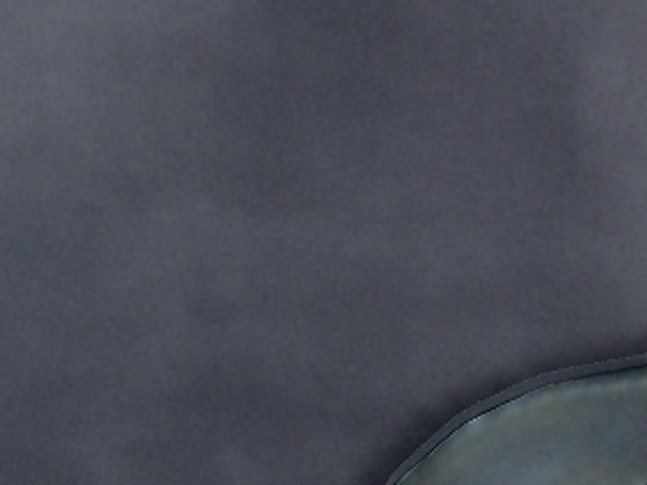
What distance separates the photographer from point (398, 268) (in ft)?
0.227

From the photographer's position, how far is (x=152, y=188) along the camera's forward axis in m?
0.068

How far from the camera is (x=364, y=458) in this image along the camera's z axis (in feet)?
0.249

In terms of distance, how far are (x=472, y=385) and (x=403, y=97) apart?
3.2 centimetres

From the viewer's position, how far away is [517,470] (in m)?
0.071

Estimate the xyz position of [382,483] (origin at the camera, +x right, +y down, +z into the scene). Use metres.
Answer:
(0.007, 0.030, 0.077)

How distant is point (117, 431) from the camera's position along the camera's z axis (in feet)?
0.251

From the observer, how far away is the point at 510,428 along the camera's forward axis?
0.230 ft

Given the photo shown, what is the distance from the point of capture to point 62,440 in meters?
0.077

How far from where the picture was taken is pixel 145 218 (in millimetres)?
69

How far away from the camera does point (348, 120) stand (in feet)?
0.215

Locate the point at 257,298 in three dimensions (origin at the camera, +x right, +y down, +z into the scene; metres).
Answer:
(-0.007, 0.006, 0.071)

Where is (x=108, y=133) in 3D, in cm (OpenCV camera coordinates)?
(-2.0, -1.0, 6.7)
